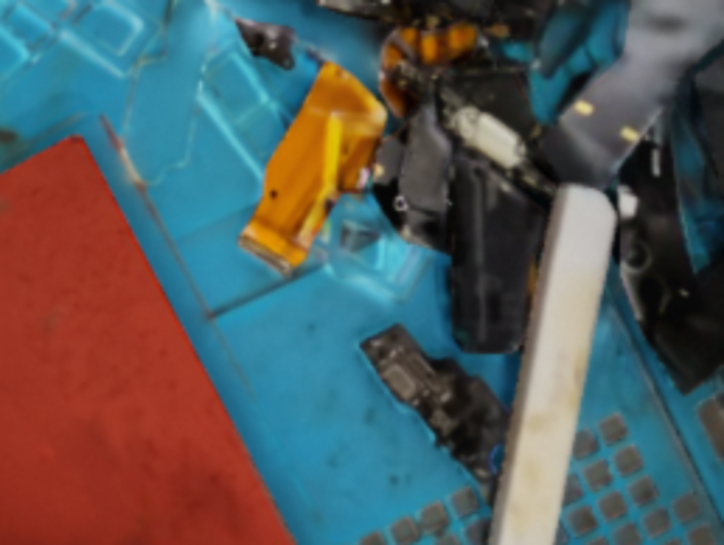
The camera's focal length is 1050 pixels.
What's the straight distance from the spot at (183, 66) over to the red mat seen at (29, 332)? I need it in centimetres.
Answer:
7 centimetres
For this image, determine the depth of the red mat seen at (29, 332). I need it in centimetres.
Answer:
23 centimetres
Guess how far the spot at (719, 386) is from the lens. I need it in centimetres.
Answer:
27 centimetres
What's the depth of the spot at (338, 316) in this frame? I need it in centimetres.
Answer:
25 centimetres
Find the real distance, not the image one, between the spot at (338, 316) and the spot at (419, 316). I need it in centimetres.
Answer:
2 centimetres
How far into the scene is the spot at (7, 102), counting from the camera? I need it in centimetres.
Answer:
23 centimetres
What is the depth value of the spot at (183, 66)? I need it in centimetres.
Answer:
24 centimetres
